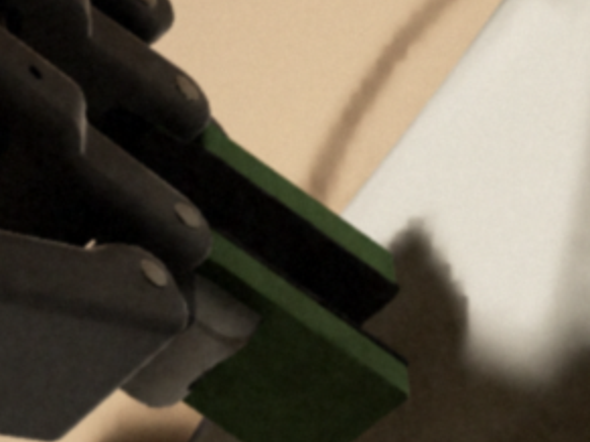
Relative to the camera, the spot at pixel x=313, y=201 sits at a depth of 51 cm.
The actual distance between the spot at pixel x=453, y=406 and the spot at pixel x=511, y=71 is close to 7 cm.
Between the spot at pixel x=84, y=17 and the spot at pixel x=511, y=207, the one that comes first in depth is the spot at pixel x=84, y=17.
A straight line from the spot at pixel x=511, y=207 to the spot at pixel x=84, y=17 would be 10 cm long.
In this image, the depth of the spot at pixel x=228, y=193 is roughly 50 cm.
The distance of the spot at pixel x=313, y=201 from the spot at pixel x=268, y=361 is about 3 cm.
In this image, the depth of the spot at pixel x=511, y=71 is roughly 59 cm.
